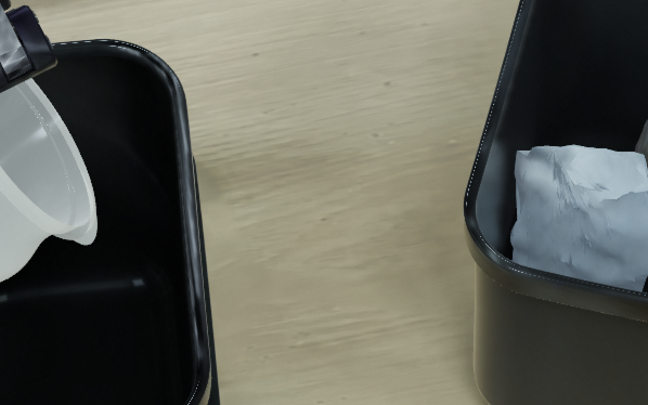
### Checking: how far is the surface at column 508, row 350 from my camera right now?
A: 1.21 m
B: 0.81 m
A

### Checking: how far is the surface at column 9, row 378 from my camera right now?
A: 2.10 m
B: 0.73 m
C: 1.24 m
C

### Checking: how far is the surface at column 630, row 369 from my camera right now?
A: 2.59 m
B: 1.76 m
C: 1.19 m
C

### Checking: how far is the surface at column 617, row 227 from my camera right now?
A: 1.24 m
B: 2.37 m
A

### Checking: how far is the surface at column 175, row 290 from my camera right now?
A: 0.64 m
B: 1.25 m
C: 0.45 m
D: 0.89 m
B

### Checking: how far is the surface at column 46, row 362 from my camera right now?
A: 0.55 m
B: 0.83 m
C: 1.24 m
C

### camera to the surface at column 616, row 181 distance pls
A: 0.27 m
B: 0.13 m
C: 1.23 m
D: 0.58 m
C

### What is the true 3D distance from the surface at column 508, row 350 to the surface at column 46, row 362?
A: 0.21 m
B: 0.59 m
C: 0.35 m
A

